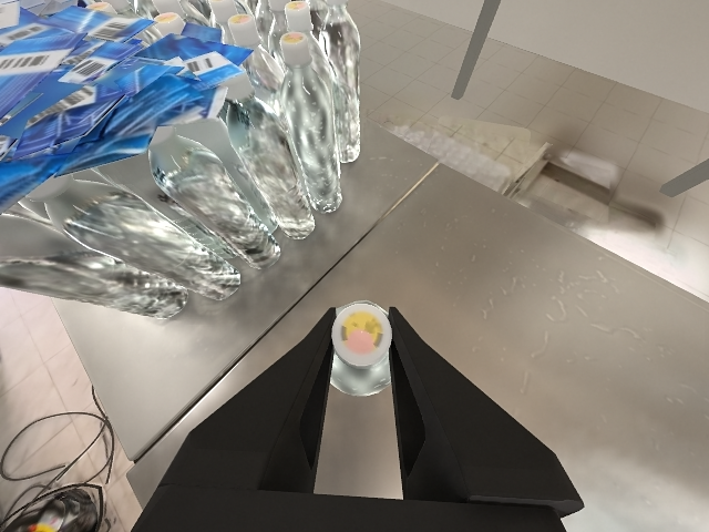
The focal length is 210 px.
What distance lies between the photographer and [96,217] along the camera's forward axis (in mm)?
173

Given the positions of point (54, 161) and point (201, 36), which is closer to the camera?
point (54, 161)

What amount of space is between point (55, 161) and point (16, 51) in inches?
4.08

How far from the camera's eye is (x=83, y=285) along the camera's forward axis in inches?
8.78

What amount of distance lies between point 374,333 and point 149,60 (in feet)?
1.011

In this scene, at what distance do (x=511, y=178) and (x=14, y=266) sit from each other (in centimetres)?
163.7

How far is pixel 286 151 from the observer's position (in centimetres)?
25.0

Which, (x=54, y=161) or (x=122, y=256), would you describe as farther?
(x=122, y=256)

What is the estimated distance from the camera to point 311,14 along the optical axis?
31.5 cm

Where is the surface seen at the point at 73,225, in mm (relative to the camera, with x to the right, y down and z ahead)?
(-222, -32, 168)

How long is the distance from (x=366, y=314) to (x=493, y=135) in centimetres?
175.1

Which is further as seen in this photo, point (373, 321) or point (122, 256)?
point (122, 256)

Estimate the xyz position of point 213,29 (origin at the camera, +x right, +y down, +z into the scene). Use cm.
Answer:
(-15.3, -25.7, 23.1)

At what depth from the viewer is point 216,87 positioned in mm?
165

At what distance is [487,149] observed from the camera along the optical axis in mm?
1306

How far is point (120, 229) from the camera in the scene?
0.606 feet

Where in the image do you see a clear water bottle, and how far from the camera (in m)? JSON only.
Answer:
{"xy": [317, 166], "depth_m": 0.319}

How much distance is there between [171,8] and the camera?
255 millimetres

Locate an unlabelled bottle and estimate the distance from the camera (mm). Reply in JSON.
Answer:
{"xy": [223, 215], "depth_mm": 241}
